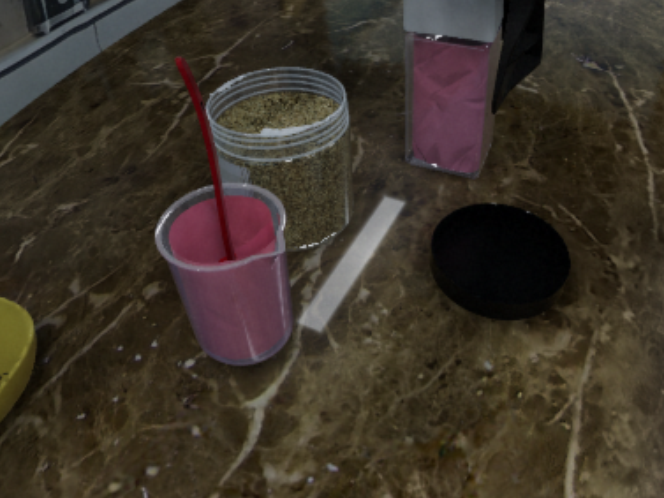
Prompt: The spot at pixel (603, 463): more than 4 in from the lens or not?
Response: yes

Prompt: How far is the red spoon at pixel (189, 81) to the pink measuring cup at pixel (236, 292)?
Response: Best guess: 3.8 in.

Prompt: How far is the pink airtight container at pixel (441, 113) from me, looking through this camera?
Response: Around 15.1 in.

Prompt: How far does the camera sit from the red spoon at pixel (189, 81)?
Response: Its depth is about 9.6 in.

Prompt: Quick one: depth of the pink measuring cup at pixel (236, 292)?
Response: Maybe 10.1 in.

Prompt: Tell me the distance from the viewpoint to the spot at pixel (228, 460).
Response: Maybe 10.3 in.

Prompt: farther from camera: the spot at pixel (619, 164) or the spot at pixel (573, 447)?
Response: The spot at pixel (619, 164) is farther.

